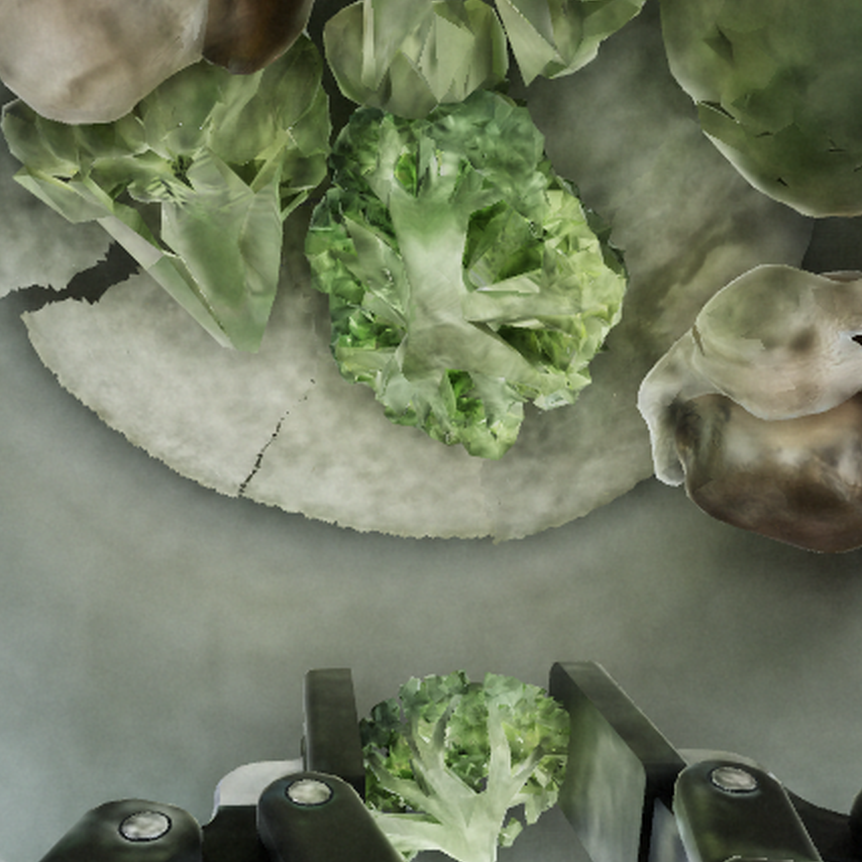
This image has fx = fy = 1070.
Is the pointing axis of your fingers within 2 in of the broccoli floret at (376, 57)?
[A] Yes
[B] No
B

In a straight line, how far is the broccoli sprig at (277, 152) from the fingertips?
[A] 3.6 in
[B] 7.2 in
A

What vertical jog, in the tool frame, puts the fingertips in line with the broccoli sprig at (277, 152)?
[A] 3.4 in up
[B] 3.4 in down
A

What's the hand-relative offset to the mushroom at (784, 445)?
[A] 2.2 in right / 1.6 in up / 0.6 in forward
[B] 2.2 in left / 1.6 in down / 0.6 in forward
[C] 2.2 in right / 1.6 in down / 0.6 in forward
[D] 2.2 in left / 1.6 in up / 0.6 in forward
A

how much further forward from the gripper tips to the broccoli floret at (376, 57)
0.6 in

